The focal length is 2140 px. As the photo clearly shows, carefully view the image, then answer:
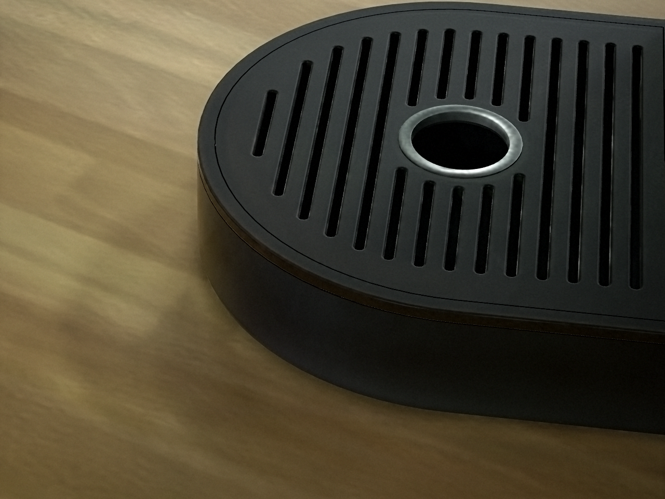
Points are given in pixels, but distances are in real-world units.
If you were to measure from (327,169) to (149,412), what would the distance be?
0.067 meters

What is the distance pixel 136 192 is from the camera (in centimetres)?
51.4

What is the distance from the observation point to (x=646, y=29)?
523mm

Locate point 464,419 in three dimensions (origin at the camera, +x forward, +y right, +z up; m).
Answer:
(0.456, 0.028, -0.036)

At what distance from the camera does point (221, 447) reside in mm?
446

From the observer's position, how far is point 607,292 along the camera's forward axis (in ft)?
1.454

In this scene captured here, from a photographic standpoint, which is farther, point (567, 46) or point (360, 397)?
point (567, 46)

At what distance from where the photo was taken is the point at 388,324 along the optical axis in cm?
44.2

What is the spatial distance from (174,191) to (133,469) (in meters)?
0.095

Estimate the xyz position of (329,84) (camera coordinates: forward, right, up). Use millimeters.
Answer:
(524, -1, 40)

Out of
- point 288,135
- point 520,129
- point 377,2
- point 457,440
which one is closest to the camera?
point 457,440

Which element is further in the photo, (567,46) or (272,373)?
(567,46)

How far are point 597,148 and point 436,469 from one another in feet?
0.288

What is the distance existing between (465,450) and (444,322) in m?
0.029

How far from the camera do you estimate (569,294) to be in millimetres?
442

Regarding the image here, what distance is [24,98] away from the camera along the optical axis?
1.781 ft

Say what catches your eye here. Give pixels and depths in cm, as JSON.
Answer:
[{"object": "slotted drip tray", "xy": [236, 167], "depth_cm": 47.3}]

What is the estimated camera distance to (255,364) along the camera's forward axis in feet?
1.532
